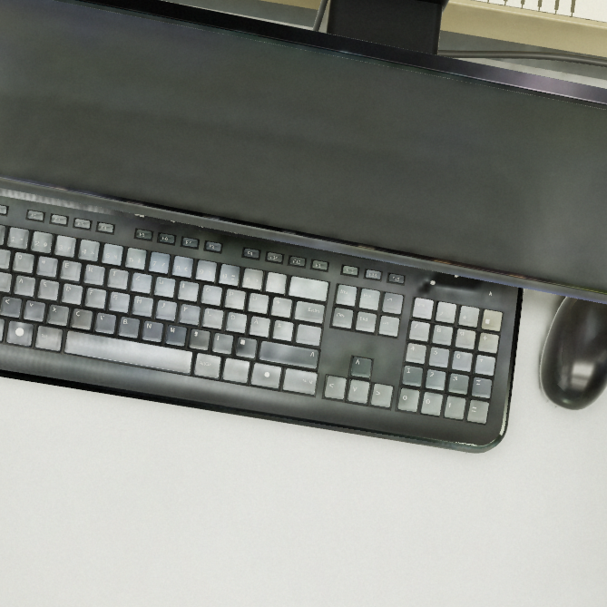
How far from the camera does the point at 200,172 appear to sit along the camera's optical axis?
38.80 inches

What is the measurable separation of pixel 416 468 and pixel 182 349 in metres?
0.21

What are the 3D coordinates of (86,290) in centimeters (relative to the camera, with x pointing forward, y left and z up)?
(122.3, 17.3, 1.0)

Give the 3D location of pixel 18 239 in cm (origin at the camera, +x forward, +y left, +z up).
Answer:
(122.2, 22.7, 5.1)

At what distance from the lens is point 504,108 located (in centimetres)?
81.0

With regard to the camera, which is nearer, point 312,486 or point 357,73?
point 357,73

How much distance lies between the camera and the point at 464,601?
4.014 feet

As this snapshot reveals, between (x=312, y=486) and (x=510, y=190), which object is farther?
(x=312, y=486)

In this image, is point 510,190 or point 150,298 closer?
point 510,190

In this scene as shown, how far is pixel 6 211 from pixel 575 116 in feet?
1.86

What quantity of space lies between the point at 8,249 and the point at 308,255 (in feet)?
0.79

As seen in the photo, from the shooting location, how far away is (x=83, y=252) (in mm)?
1225

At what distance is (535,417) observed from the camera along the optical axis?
1.27 meters

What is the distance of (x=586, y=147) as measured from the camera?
0.84m

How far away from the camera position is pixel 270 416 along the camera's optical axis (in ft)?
4.04

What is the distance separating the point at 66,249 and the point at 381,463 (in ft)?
1.00

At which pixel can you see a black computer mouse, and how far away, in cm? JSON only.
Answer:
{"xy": [592, 325], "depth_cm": 125.0}

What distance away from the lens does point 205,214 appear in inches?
41.91
